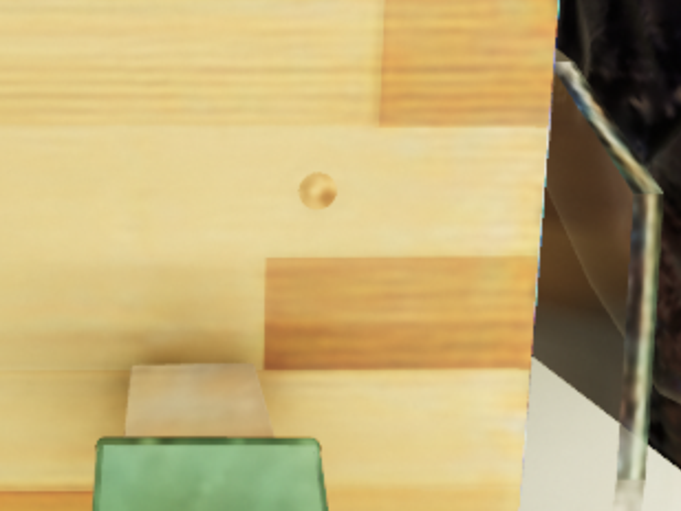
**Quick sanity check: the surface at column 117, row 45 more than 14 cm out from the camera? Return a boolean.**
False

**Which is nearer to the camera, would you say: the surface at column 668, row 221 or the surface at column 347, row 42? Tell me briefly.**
Closer: the surface at column 347, row 42

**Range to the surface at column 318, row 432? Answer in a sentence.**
It's 15.8 cm away.

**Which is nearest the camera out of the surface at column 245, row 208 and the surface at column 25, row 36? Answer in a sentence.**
The surface at column 25, row 36 is closer.

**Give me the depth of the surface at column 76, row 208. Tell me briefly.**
Roughly 12.0 cm from the viewpoint.

